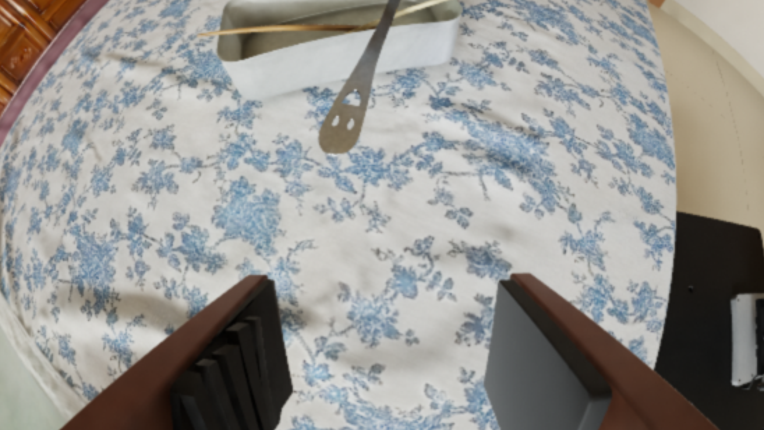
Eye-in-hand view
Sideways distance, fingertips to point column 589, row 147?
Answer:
It comes to 0.186 meters to the right.
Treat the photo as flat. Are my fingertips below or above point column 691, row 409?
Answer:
In the photo, the fingertips are above point column 691, row 409.
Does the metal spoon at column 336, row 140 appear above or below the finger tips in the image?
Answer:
In the image, the metal spoon at column 336, row 140 is above the finger tips.
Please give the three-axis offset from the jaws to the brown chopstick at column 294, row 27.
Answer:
To get to the brown chopstick at column 294, row 27: 0.085 meters to the left, 0.164 meters up and 0.237 meters forward.
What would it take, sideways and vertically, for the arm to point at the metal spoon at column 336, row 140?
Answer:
Shift it 0.023 meters to the left and 0.044 meters up.
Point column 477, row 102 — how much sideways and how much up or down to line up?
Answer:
Move 0.079 meters to the right and 0.091 meters up to align with point column 477, row 102.
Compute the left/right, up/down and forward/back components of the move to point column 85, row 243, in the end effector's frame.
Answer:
In the end effector's own frame, reaching point column 85, row 243 takes a move of 0.309 meters to the left, 0.023 meters down and 0.180 meters forward.
